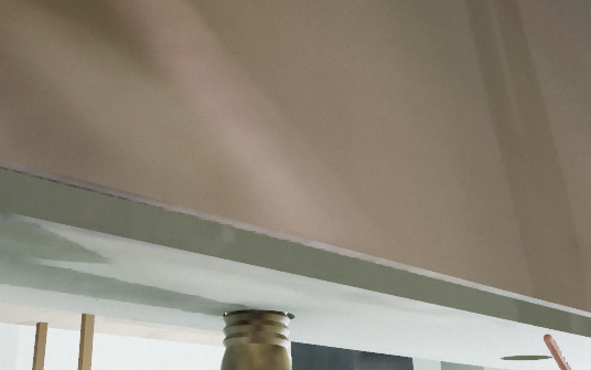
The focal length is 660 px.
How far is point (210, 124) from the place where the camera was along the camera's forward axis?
0.238 feet

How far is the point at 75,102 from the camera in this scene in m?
0.062

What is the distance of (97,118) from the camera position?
6.3 centimetres

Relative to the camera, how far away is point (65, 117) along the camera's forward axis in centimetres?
6.1

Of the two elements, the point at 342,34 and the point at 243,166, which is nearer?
the point at 243,166

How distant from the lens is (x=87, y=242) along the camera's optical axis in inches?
2.53

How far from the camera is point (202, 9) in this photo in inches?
3.05

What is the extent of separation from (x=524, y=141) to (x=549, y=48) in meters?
0.034

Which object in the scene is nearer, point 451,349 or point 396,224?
point 396,224

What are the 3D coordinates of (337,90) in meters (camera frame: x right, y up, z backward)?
(0.006, 0.013, -0.090)

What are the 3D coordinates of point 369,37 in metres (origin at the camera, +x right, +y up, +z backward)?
(0.011, 0.022, -0.100)

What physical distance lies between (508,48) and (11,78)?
0.331ft

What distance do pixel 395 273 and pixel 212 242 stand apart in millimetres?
30

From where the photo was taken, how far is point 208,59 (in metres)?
0.076

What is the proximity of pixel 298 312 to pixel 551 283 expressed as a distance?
1.78 inches

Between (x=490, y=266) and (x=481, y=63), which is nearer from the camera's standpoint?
(x=490, y=266)

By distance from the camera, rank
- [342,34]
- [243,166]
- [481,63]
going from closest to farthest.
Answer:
1. [243,166]
2. [342,34]
3. [481,63]

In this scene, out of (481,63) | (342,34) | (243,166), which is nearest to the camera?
(243,166)

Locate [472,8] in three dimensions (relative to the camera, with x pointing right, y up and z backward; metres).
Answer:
(0.033, 0.033, -0.126)

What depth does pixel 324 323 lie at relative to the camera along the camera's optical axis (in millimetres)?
108

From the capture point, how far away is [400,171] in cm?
9.4
